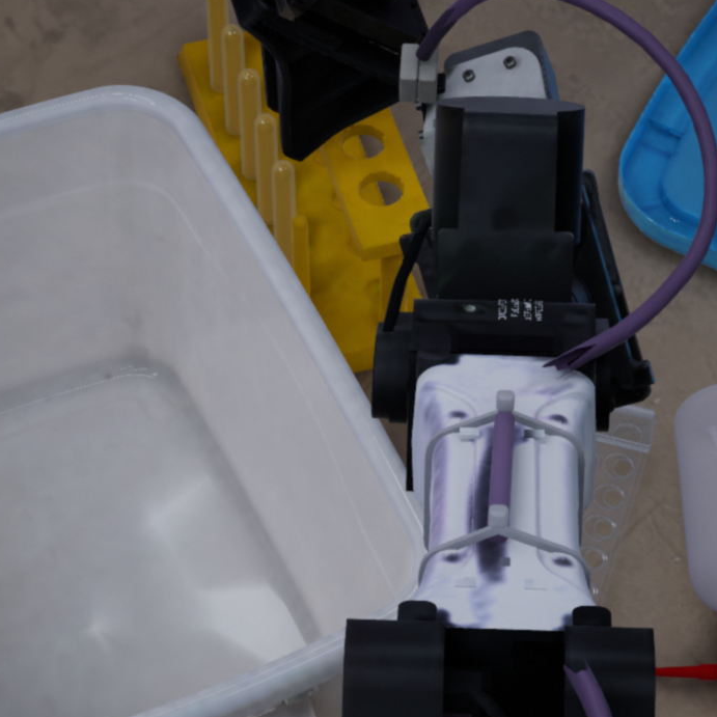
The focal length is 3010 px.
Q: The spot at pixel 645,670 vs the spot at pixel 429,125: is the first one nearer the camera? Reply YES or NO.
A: YES.
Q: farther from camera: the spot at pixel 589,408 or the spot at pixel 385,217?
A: The spot at pixel 385,217.
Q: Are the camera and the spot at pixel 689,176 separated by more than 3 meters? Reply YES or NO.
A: NO.
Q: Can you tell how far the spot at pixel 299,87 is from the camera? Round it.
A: 1.4 meters.
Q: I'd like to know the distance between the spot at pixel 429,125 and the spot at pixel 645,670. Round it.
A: 0.4 meters.
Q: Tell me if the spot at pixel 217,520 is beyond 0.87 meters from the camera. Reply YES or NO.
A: YES.
